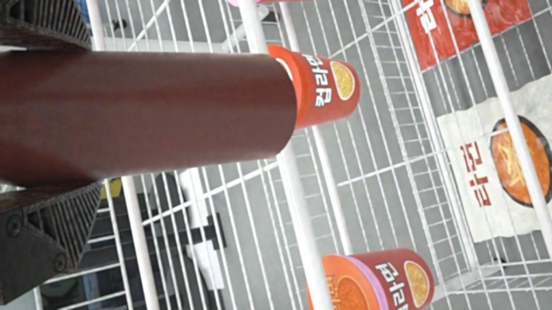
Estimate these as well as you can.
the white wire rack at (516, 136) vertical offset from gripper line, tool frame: 0.021 m down
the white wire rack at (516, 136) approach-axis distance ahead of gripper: 0.265 m
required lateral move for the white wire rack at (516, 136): right
